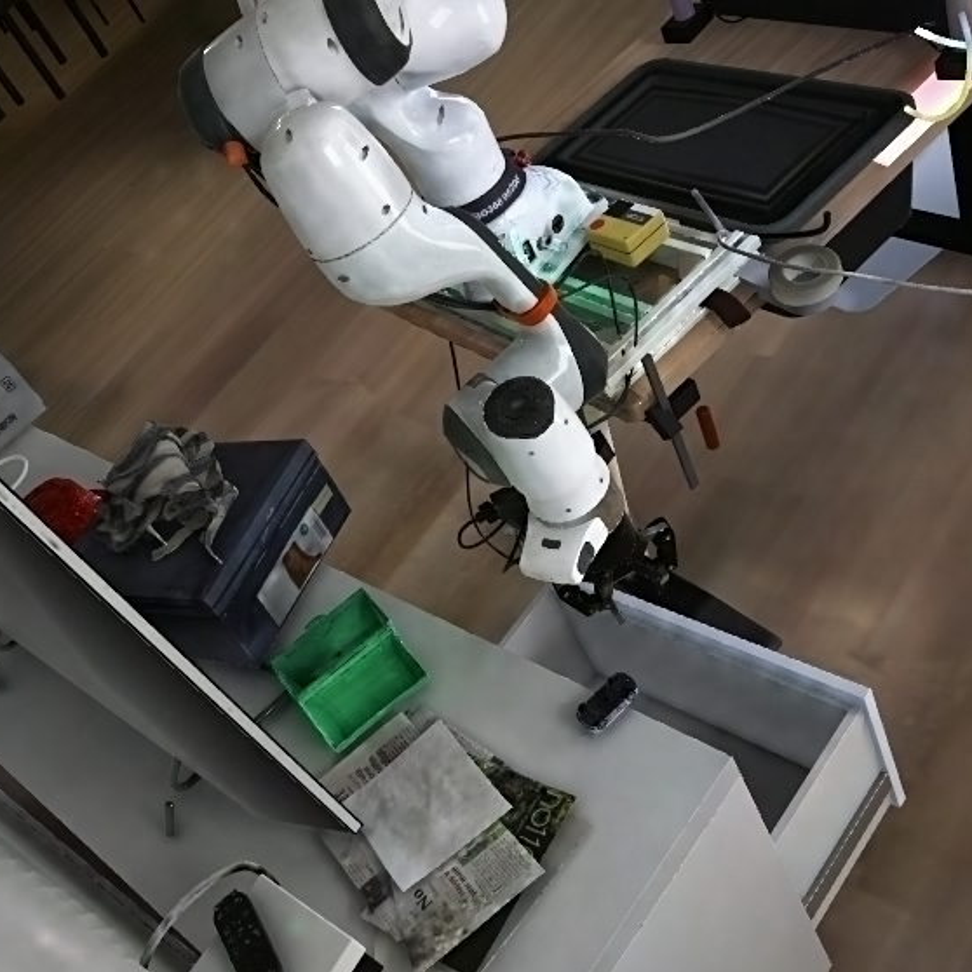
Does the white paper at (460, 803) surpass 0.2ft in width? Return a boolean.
true

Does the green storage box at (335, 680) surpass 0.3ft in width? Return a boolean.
true

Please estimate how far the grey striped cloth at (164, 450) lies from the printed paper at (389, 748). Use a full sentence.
The estimated distance from the printed paper at (389, 748) to the grey striped cloth at (164, 450) is 1.6ft.

